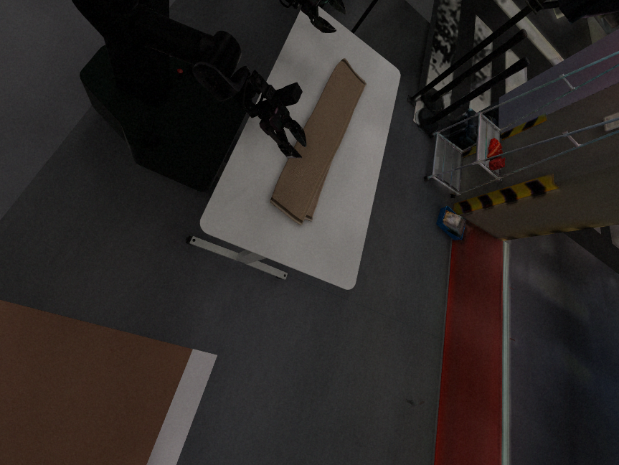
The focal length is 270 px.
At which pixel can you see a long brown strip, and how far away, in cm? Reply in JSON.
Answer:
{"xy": [335, 116], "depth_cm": 110.6}

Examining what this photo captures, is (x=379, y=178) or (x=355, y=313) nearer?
(x=355, y=313)

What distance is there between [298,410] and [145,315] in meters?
1.023

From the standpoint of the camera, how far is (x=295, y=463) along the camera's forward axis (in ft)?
5.114

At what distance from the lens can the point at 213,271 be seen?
152.7cm

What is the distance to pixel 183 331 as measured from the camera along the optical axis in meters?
1.407

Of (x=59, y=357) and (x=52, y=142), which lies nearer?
(x=59, y=357)

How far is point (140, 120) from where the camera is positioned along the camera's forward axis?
1.185 m

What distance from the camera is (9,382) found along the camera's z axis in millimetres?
1084

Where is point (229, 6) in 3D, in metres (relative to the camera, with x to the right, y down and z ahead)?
(-0.593, -1.697, 1.900)

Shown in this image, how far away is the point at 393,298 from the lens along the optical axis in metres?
2.111

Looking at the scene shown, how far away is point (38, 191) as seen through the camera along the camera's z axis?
1221mm

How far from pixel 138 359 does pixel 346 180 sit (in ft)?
4.253

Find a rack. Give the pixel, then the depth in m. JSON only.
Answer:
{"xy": [445, 172], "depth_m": 2.389}

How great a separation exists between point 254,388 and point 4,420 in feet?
3.353

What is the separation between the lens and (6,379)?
1.081 m

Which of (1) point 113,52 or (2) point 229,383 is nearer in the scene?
(1) point 113,52

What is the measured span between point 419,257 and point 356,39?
5.687 feet

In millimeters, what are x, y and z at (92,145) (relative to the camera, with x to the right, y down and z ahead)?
(-1142, -462, 1351)
